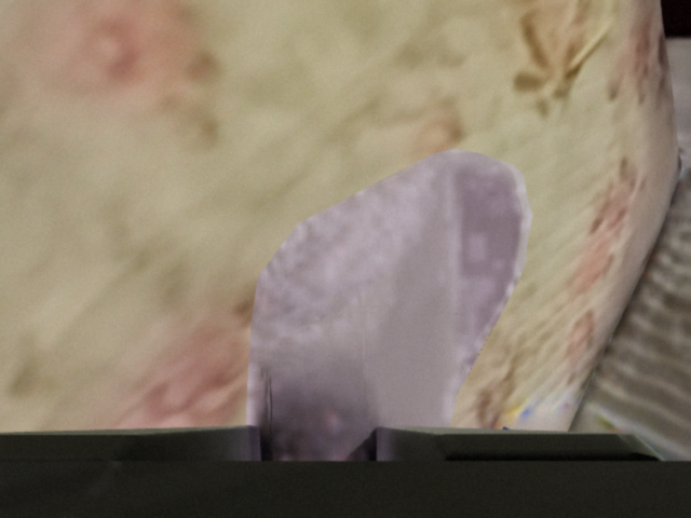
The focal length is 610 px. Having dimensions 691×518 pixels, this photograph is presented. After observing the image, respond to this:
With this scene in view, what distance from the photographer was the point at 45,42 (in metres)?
0.20

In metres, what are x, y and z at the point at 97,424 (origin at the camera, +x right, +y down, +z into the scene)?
(-0.089, 0.060, 0.221)

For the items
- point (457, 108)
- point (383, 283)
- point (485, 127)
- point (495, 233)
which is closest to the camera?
point (383, 283)

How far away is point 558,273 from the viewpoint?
0.48 metres

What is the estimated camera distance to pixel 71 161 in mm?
203

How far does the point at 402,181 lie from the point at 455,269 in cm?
4.3

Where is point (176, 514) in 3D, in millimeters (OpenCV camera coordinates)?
(-12, 18, 42)

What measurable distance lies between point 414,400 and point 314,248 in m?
0.04

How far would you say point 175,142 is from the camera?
0.22m

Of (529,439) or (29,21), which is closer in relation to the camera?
(529,439)

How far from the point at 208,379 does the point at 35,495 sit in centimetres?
21.2

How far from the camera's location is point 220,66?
0.23 meters

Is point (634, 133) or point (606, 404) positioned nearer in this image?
point (634, 133)

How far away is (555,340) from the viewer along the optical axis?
0.52 m

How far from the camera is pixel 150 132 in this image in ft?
0.71

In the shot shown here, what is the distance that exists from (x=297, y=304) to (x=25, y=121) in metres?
0.13

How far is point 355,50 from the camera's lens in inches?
10.42
